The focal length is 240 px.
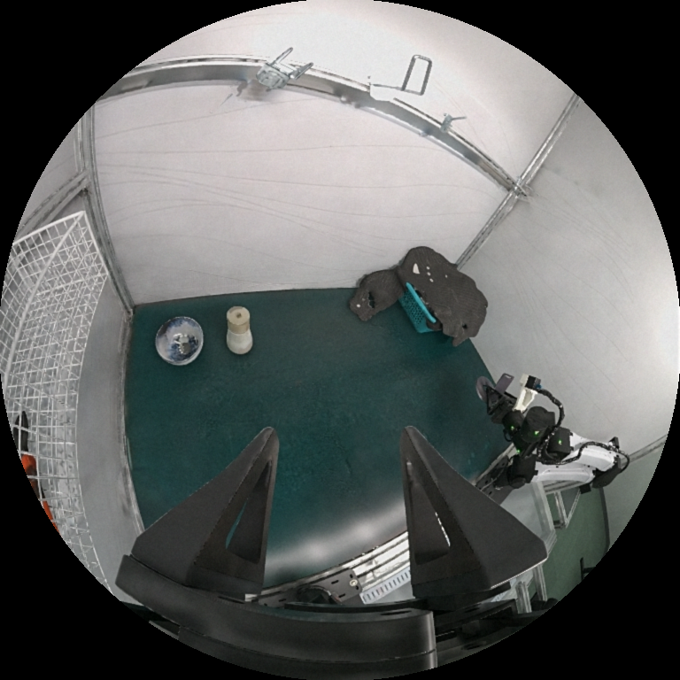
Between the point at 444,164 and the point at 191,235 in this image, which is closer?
the point at 191,235

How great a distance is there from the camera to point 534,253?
0.593m

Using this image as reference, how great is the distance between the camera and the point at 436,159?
1.476 feet

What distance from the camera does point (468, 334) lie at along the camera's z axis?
728 mm

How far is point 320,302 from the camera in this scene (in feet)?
2.284

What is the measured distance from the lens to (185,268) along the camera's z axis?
500 mm

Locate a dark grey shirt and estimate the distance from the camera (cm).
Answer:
(463, 298), 73.1 cm

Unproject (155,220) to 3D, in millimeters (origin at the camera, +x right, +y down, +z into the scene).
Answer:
(-401, -261, 353)

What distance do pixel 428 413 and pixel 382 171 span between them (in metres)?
0.639

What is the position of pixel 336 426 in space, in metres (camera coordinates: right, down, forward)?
(-0.007, 0.192, 0.500)

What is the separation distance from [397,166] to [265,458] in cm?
62.2

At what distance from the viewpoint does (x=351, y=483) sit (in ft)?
1.420

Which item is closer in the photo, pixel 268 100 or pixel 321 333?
pixel 268 100

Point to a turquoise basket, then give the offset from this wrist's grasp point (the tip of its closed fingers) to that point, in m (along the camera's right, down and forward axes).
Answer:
[421, 328], offset (0.263, -0.081, 0.635)

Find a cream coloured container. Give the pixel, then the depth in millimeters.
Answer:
[243,344], 491 millimeters

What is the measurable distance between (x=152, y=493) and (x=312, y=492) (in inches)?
12.90

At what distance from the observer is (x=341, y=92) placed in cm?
26.6

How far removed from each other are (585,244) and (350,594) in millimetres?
1118

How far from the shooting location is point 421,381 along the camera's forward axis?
651 mm

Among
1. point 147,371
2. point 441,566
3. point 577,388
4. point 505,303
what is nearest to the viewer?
point 441,566
